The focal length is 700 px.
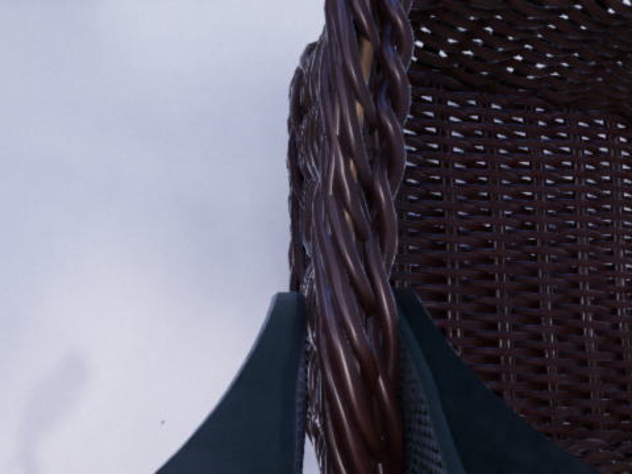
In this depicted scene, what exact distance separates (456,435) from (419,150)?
0.496 feet

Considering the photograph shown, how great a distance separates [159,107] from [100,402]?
0.110 metres

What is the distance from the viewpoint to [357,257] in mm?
126

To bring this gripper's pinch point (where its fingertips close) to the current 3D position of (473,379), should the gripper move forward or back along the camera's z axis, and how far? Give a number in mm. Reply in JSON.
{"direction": "back", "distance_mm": 36}

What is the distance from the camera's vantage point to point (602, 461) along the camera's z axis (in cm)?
23.6

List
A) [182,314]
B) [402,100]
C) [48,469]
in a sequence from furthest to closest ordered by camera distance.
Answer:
[182,314] > [48,469] > [402,100]

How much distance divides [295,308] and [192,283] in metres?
0.138

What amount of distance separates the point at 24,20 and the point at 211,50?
2.71 inches

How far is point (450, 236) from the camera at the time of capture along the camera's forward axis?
0.232 meters

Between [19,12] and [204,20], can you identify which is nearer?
[19,12]

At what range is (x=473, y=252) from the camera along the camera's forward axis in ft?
0.787

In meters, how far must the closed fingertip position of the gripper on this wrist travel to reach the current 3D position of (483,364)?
0.104

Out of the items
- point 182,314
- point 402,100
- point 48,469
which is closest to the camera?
point 402,100

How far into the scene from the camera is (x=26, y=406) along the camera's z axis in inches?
9.12

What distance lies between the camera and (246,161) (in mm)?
277

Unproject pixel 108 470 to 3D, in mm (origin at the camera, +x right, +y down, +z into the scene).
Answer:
(-72, 81, 241)

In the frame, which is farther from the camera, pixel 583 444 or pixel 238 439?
pixel 583 444

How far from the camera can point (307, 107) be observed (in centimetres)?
20.7

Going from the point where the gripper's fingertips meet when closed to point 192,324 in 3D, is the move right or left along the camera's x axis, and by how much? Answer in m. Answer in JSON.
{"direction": "left", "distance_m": 0.053}

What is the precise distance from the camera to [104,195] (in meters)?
0.251

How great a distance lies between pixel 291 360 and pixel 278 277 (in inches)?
6.42

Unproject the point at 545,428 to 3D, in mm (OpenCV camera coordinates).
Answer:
(78, 65, 240)

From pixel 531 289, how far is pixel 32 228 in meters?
0.176

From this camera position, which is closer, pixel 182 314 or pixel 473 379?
pixel 473 379

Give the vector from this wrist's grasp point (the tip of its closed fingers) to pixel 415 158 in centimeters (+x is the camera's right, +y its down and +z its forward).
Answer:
(2.5, -4.5, 8.5)

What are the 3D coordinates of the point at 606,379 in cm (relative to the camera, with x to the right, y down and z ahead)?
(10.7, 5.3, 26.0)

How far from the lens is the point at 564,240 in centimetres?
25.9
